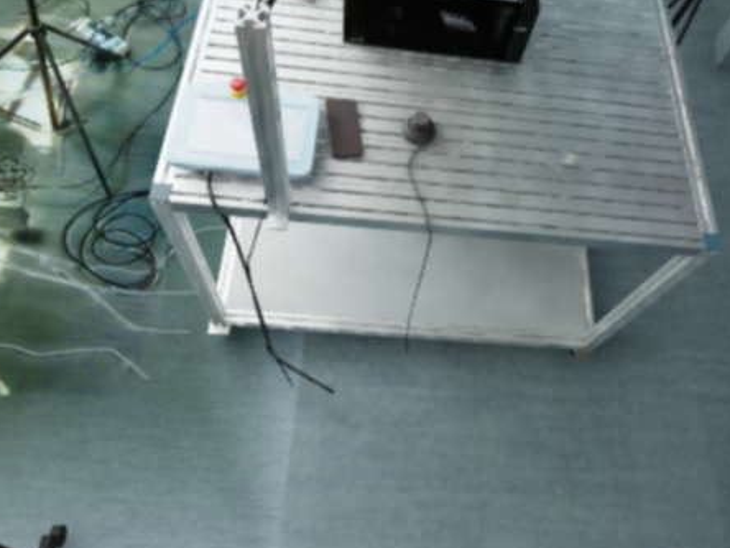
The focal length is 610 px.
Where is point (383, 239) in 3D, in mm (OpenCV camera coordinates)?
(66, -116, 2042)

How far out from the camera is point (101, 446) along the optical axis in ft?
6.231

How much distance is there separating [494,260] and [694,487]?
0.953m

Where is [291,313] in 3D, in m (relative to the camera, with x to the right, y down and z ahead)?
(-0.220, 0.119, 1.928)

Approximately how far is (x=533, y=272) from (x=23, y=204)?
1.745 m

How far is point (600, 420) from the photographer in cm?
198.5

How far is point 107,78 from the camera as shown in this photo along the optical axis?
7.976 ft

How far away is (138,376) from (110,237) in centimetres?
49.9

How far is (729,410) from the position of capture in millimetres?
2014

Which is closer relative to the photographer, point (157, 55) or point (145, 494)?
point (145, 494)

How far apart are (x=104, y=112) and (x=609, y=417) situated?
2108 mm

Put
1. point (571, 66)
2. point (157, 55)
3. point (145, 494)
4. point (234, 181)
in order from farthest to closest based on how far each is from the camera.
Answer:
1. point (157, 55)
2. point (145, 494)
3. point (571, 66)
4. point (234, 181)

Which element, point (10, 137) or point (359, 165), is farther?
point (10, 137)

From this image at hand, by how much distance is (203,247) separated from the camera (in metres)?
2.165

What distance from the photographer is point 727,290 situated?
2193 millimetres

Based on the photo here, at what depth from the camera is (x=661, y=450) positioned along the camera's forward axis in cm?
195.4

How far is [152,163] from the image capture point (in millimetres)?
2288
